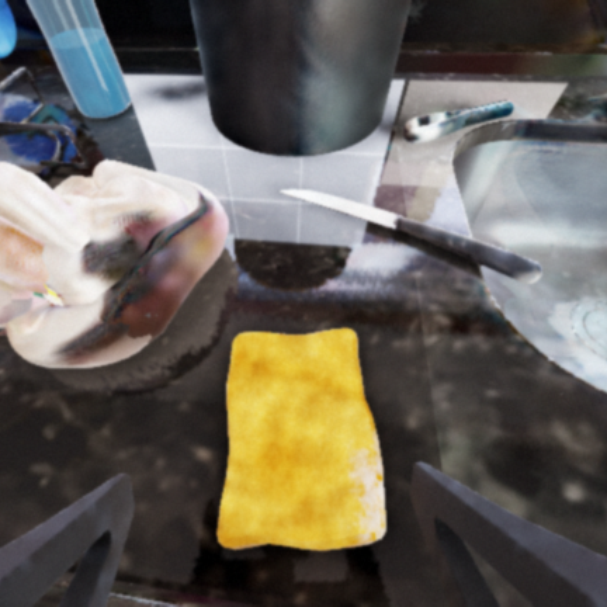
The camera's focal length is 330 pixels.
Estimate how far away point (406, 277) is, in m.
0.229
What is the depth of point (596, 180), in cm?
37.2
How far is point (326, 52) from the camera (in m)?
0.241
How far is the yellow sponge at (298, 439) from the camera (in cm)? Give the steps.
Physical size ≈ 7.1 cm
Edges: (229, 439), (377, 439)
Apparent size = 377 - 229 = 148 px
Distance from the camera = focal length × physical size / apparent size = 330 × 7.1 / 148 = 15.8 cm
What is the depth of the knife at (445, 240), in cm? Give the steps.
Physical size ≈ 17.4 cm
Edges: (308, 189), (540, 276)
Apparent size = √((540 - 308)² + (276 - 189)²) = 248 px
Distance from the camera = focal length × physical size / apparent size = 330 × 17.4 / 248 = 23.2 cm
